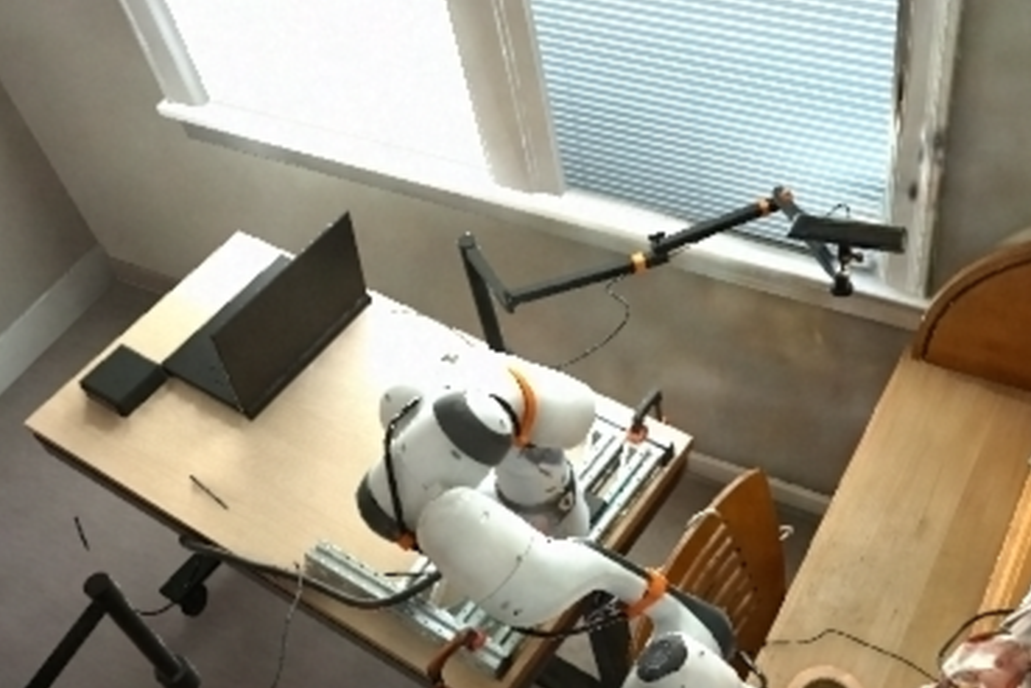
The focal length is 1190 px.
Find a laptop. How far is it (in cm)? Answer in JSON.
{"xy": [241, 345], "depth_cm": 213.1}
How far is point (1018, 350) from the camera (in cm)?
203.8
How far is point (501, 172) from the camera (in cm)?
245.1
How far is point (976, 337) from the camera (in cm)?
205.9
